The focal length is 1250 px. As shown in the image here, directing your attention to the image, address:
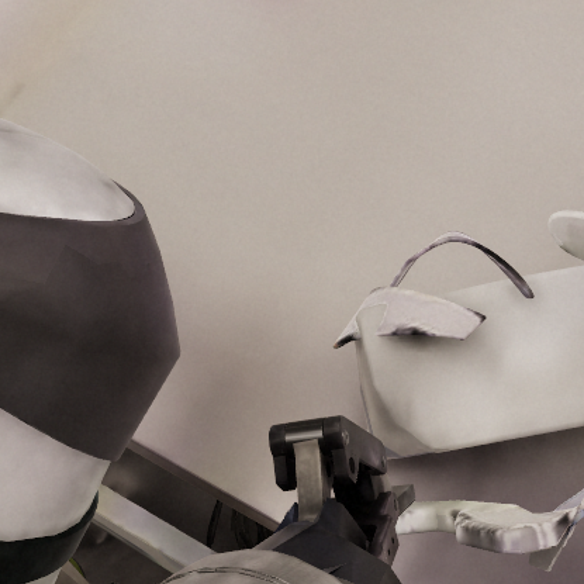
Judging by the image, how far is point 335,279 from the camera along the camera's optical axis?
81.3cm

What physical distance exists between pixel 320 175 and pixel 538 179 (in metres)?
0.145

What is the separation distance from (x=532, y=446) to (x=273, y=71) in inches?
13.63

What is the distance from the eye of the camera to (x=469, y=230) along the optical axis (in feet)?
2.680

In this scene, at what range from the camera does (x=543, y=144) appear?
84.4cm

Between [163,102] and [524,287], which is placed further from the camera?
[163,102]

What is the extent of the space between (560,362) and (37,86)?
47.6 centimetres

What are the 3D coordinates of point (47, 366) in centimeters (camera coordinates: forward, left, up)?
(23.2, 4.6, -1.4)

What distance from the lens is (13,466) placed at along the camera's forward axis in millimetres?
240

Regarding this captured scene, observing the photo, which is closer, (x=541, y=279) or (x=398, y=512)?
(x=398, y=512)

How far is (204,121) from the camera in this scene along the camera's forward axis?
2.954 feet

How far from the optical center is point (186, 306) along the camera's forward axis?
32.27 inches

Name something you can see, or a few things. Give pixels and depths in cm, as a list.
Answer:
- white vr headset (474, 365): 66.7 cm

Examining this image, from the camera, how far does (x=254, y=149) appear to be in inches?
34.63

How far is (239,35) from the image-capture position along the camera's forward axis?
36.98 inches

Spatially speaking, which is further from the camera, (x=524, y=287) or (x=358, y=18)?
(x=358, y=18)

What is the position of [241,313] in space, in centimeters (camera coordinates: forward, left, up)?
(81.0, 3.3, -1.4)

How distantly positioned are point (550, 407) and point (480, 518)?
0.275 ft
